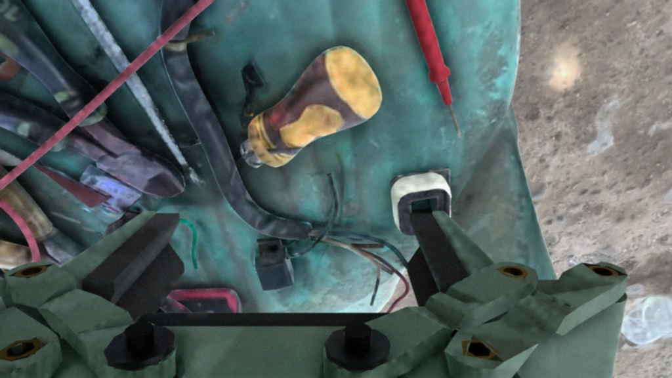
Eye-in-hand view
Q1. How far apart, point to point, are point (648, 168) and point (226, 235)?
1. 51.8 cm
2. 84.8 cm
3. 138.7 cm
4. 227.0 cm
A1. 2. 84.8 cm

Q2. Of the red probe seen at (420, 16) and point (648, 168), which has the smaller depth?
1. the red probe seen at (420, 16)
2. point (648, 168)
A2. 1. the red probe seen at (420, 16)

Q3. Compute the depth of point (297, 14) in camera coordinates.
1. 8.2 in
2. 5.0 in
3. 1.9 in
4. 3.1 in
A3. 1. 8.2 in

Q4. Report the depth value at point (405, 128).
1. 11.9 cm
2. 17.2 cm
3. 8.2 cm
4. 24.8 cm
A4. 4. 24.8 cm

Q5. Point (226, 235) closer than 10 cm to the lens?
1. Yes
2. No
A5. 2. No

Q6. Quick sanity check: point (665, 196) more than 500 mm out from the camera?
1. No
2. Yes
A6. 2. Yes

